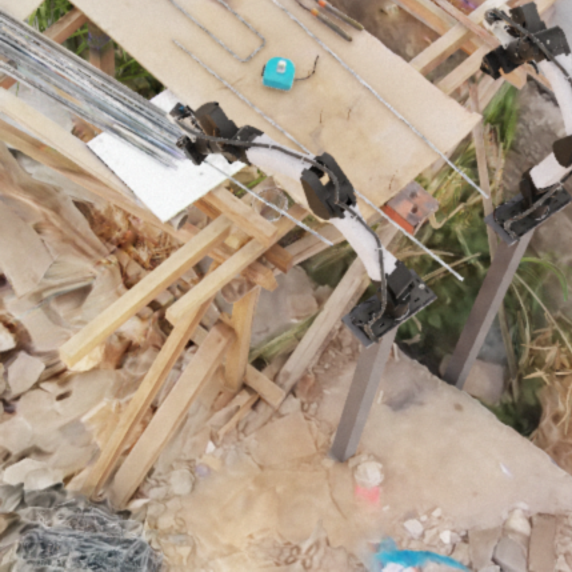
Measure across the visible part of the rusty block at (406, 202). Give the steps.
Actual size ≈ 8.5 cm
Opposite edges: (397, 194), (422, 217)
Apparent size = sqrt((422 - 397)^2 + (217 - 194)^2) = 34 px
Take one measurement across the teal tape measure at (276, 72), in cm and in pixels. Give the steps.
Actual size ≈ 8.2 cm
Opposite edges: (262, 69), (294, 76)
Apparent size = sqrt((294 - 262)^2 + (76 - 69)^2) = 33 px
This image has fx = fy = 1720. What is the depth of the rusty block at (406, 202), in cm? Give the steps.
Depth = focal length * actual size / apparent size = 1720 * 8.5 / 34 = 430.0 cm
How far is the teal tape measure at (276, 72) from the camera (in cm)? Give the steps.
Depth = focal length * actual size / apparent size = 1720 * 8.2 / 33 = 427.4 cm
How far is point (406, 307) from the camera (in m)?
4.049
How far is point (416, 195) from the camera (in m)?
4.255
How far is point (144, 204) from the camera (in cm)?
413.6
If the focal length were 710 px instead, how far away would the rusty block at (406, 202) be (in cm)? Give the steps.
Depth = focal length * actual size / apparent size = 710 * 8.5 / 34 = 177.5 cm
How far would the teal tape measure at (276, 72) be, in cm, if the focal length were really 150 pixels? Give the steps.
Depth = focal length * actual size / apparent size = 150 * 8.2 / 33 = 37.3 cm
